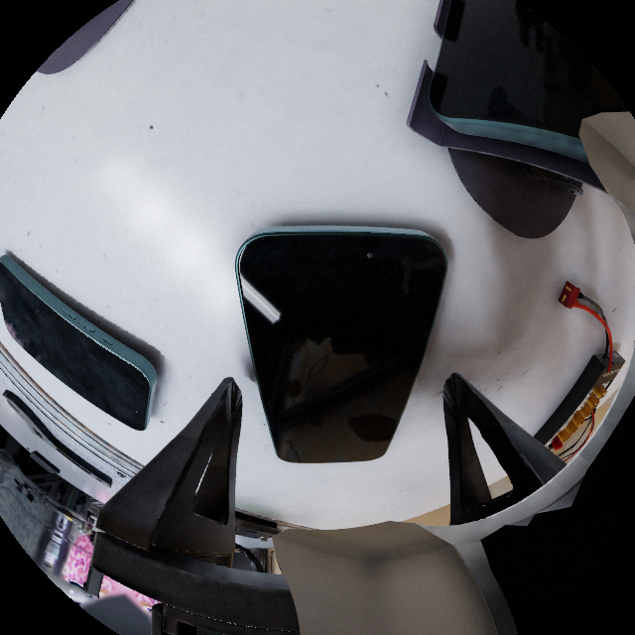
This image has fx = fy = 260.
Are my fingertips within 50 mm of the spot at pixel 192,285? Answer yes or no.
No
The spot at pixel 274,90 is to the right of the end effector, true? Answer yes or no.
No
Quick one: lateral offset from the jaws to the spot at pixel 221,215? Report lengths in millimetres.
Left 46 mm
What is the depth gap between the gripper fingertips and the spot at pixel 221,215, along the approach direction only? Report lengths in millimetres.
23 mm
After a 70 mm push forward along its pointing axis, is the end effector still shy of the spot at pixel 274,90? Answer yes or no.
No
